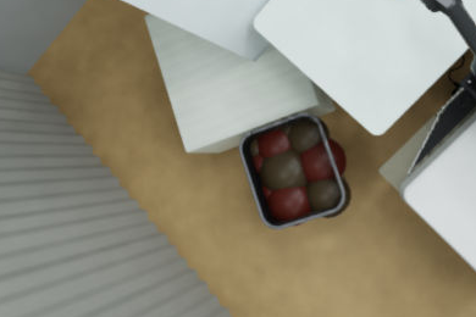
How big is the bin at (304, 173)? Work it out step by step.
Real size ≈ 40.0 cm
Edges: (280, 119), (314, 219)
Apparent size = √((314 − 280)² + (219 − 119)²) = 106 px
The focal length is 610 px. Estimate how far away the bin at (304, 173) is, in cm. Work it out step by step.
Depth = focal length × real size / apparent size = 610 × 40.0 / 106 = 230.2 cm
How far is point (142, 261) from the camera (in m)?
2.586
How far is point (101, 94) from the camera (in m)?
3.155
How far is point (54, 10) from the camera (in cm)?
309.4
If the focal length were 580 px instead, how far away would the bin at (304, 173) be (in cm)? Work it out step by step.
Depth = focal length × real size / apparent size = 580 × 40.0 / 106 = 218.9 cm
